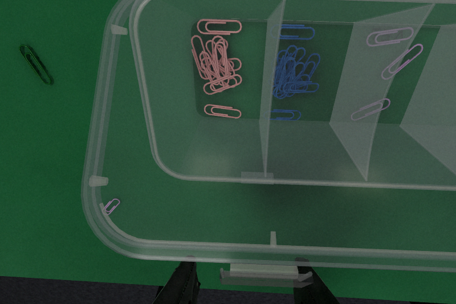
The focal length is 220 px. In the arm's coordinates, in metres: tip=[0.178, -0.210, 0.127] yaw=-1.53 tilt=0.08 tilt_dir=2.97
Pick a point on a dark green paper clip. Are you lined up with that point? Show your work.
Dark green paper clip: pixel (31, 65)
Spot straight below the gripper: (245, 145)
Gap right in the picture ≈ -0.153 m
Gap up in the picture ≈ 0.061 m
Picture right, in the arm's axes = (cos(yaw), sin(yaw)) = (cos(-1.53), sin(-1.53)) = (0.041, -0.999)
Picture up, in the arm's axes = (-sin(yaw), cos(yaw)) = (0.999, 0.041)
Move = gap right × picture right + gap up × picture up = -0.153 × (0.041, -0.999) + 0.061 × (0.999, 0.041) = (0.055, 0.155) m
Goal = tip + move = (0.178, -0.210) + (0.055, 0.155) = (0.233, -0.055) m
Length of the move = √(0.055² + 0.155²) = 0.164 m
Lined up (within 0.02 m)? 0.164 ≥ 0.02, so no
